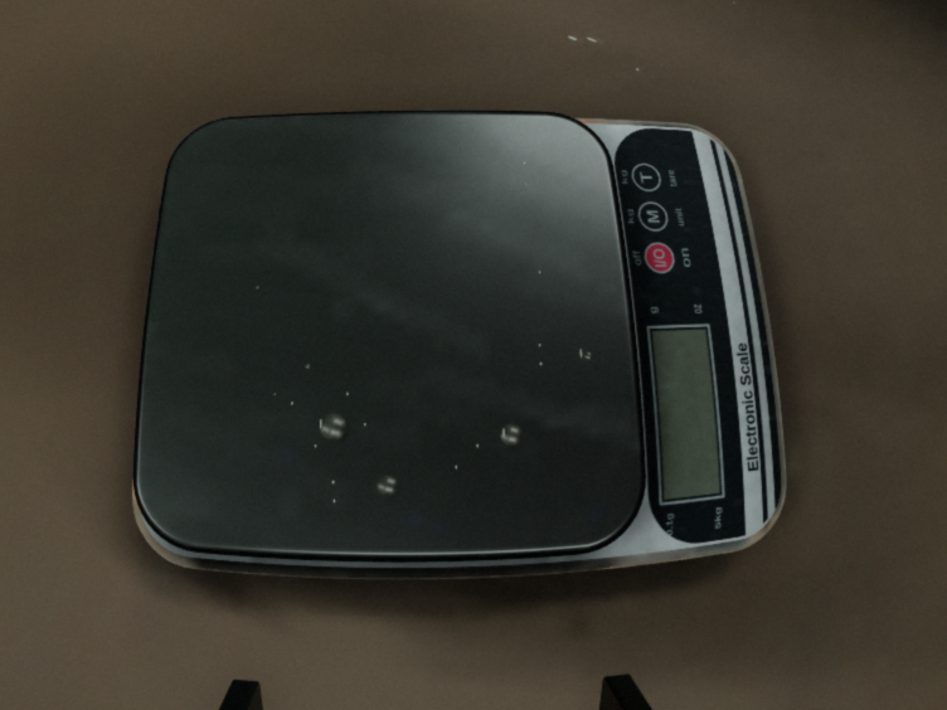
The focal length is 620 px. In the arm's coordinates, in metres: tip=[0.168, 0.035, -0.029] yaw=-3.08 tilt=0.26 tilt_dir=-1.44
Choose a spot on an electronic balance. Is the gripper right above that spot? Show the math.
Electronic balance: at (329, 356)
Spot straight below the gripper: (430, 662)
Offset right in the image ≈ -0.028 m
Offset up in the image ≈ 0.093 m
Image right, in the arm's axes = (cos(yaw), sin(yaw)) = (cos(-3.08), sin(-3.08)) = (-0.998, -0.062)
Image up, in the arm's axes = (-sin(yaw), cos(yaw)) = (0.062, -0.998)
Move = offset right * image right + offset up * image up = -0.028 * (-0.998, -0.062) + 0.093 * (0.062, -0.998) = (0.034, -0.091) m
New position = tip + move = (0.168, 0.035) + (0.034, -0.091) = (0.202, -0.056) m
Length of the move = sqrt(0.034^2 + (-0.091)^2) = 0.097 m
Lined up (within 0.02 m)? 0.097 >= 0.02, so no
